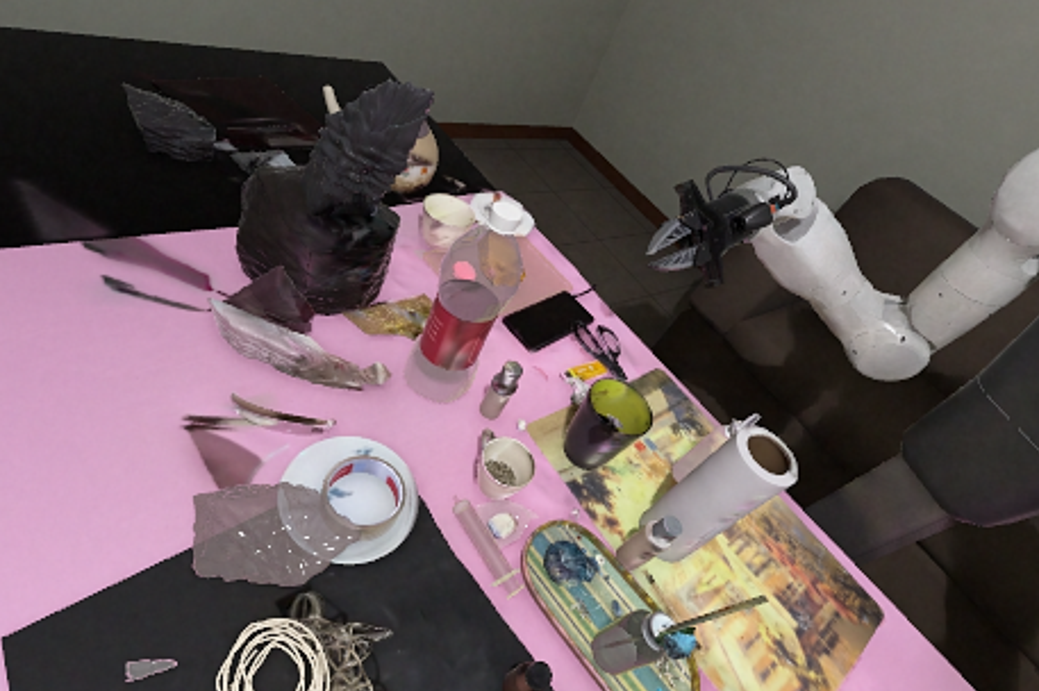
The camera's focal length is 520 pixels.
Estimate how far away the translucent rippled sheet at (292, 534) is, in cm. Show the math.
Real size ≈ 15.2 cm
Edge pixels: (195, 534), (361, 534)
Size in the image = 361 - 195 = 166 px
Distance from the camera = focal length · real size / size in the image = 520 · 15.2 / 166 = 47.6 cm
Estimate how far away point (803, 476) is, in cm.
170.0
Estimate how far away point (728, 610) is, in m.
0.424
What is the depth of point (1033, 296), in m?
1.613
